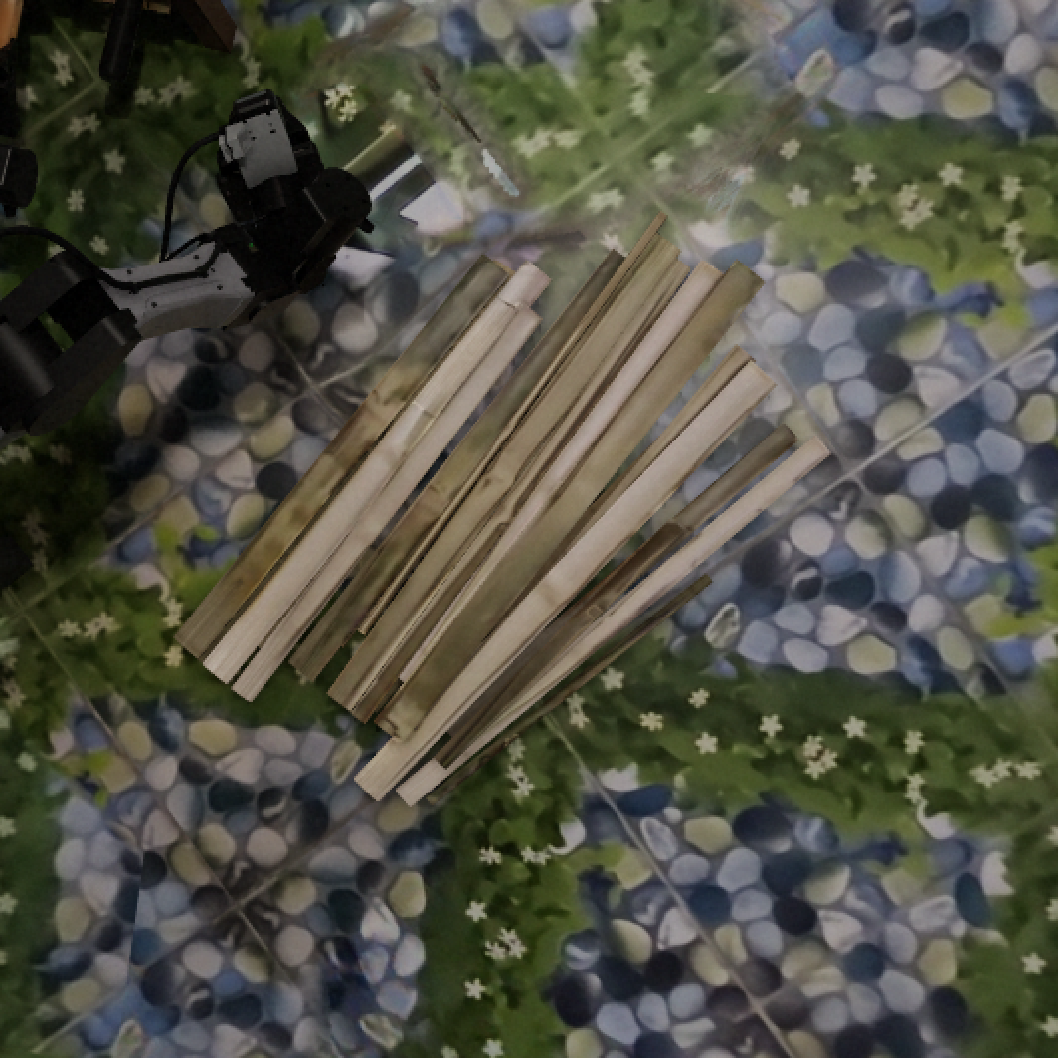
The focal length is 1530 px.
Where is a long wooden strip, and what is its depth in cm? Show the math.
Pixel: (496, 474)
Opposite edges: (338, 703), (669, 240)
Apparent size = sqrt((669 - 338)^2 + (703 - 240)^2) = 569 px
Real size ≈ 62.9 cm
Distance from the camera = focal length * real size / apparent size = 1530 * 62.9 / 569 = 169.1 cm
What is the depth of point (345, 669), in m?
1.742
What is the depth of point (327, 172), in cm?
139.5
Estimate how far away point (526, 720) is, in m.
1.745
